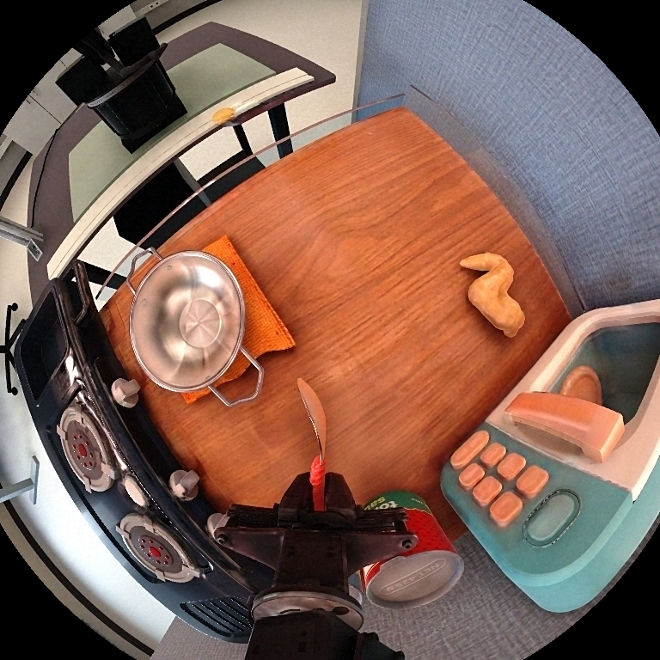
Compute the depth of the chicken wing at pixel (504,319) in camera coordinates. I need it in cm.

Approx. 17.4 cm.

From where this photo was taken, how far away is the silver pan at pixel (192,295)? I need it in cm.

Approx. 18.9 cm.

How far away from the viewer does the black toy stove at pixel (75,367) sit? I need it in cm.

Approx. 14.9 cm.

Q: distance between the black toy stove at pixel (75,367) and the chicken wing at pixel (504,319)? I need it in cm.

Approx. 35.8 cm.

